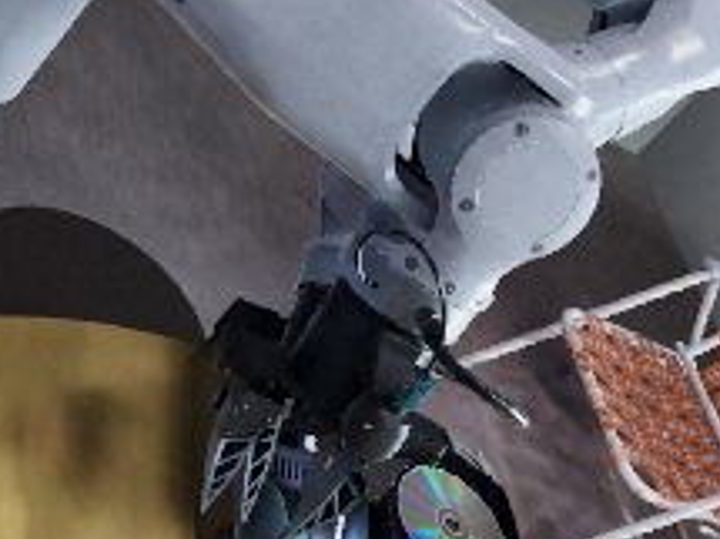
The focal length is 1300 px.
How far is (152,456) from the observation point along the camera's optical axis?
3.423 ft

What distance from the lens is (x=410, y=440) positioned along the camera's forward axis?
719mm

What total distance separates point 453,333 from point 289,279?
6.738ft

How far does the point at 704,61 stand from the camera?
0.999 m

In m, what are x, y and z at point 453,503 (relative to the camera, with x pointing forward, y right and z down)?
(1.125, 0.082, 0.205)

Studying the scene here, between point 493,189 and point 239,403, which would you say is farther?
point 239,403

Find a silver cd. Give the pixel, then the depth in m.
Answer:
(430, 513), 1.095 m

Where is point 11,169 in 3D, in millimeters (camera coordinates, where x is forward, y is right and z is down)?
(2416, -623, -177)

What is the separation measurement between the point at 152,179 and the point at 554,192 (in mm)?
2103

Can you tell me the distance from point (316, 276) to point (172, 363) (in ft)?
1.060

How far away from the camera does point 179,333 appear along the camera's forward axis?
161.5cm

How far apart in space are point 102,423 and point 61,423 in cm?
3.6

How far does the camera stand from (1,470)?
37.18 inches

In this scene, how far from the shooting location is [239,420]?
2.258ft

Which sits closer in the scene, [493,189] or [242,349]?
[493,189]

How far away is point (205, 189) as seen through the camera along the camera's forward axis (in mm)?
2758

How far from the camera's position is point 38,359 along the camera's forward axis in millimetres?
1042
